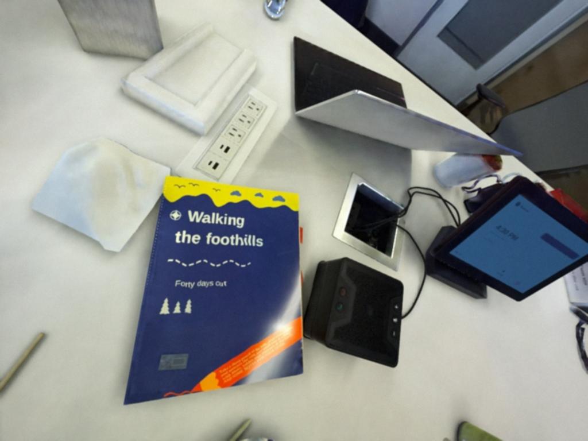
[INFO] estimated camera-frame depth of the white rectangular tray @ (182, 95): 330 mm.
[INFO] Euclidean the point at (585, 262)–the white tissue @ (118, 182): 787 mm.
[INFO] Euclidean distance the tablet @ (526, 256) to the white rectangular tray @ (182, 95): 675 mm.
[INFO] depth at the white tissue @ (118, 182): 247 mm.
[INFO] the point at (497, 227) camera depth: 350 mm.
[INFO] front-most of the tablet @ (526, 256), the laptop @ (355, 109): The laptop.
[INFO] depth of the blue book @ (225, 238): 264 mm.
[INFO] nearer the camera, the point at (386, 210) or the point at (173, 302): The point at (173, 302).
